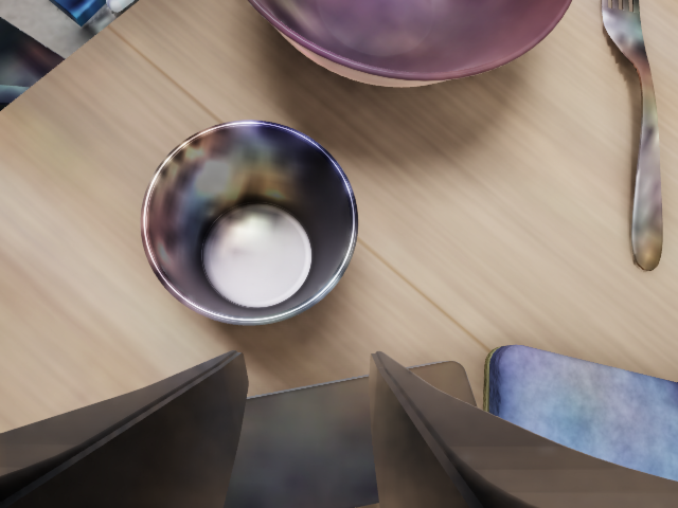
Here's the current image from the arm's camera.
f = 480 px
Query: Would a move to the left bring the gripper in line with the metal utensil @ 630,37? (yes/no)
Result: no
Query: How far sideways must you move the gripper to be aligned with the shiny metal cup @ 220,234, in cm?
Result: 4.6 centimeters to the left
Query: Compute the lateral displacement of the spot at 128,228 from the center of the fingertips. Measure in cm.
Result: 8.7 centimeters to the left
